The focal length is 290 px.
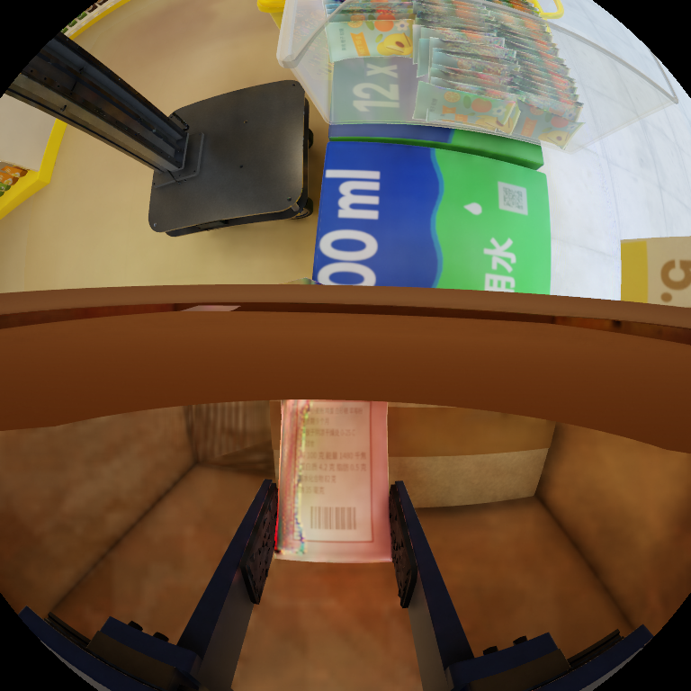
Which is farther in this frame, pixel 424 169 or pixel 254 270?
pixel 254 270

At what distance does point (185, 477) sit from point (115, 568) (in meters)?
0.127

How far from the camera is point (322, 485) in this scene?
0.112 meters

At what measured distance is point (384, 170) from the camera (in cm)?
22.0

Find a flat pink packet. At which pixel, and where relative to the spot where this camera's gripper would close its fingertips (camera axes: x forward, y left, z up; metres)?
(334, 519), offset (-0.015, -0.001, 0.002)

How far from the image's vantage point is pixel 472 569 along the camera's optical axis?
0.139 meters

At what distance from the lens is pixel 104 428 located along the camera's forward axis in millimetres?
147

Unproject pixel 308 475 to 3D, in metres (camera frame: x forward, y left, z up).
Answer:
(0.114, 0.016, -0.055)

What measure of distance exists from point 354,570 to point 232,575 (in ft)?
0.395

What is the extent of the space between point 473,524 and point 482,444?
6.8cm

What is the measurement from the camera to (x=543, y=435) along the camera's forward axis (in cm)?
18.6

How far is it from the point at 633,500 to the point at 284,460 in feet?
0.666

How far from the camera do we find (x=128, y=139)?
0.458 metres

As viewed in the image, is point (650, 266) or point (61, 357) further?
point (650, 266)

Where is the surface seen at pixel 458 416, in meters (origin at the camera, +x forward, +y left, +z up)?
(0.188, -0.078, -0.049)

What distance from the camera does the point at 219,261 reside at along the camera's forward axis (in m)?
1.139

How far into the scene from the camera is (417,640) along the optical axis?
0.055 meters

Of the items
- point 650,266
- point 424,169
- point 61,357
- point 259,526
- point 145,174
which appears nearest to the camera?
point 61,357
